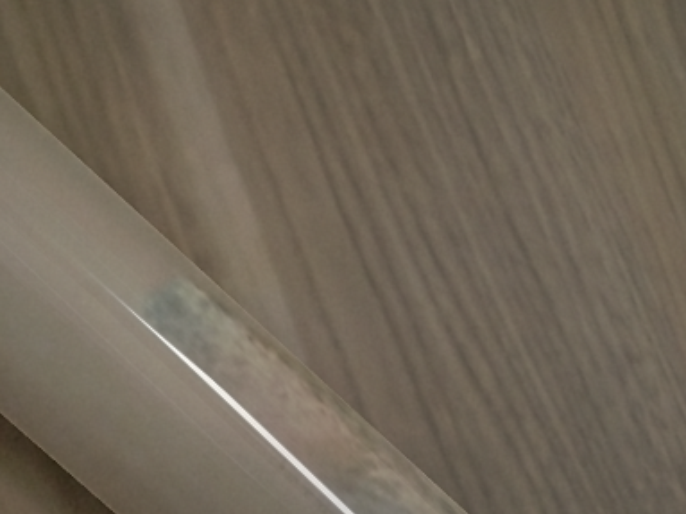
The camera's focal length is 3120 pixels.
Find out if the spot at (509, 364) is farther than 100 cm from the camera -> No.
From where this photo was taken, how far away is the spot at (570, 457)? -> 58.2 cm.
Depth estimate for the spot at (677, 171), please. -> 64.8 cm.
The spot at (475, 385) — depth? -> 57.1 cm.
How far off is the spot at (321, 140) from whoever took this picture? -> 57.2 cm.
